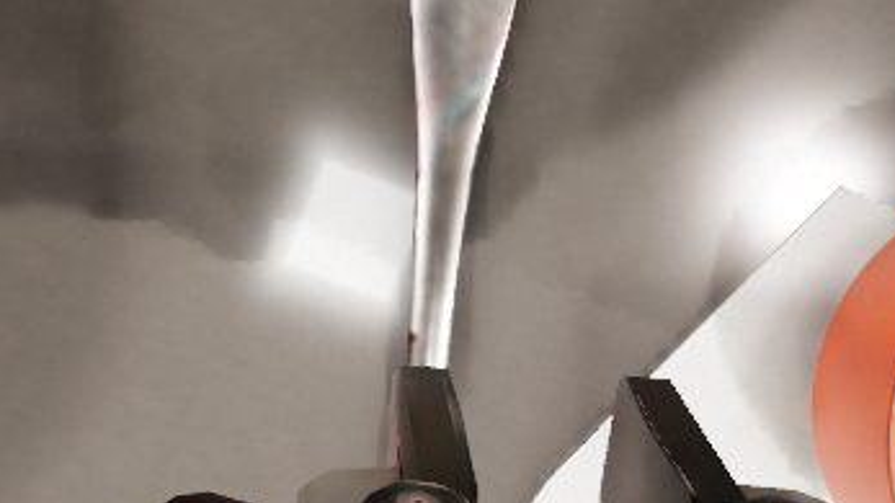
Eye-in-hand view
alignment move for the silver fork at [483, 1]? Round it. -> 0 cm left / 5 cm up
how far in front of the tool tip is the silver fork at [483, 1], along the approach
Round it. -> ~6 cm
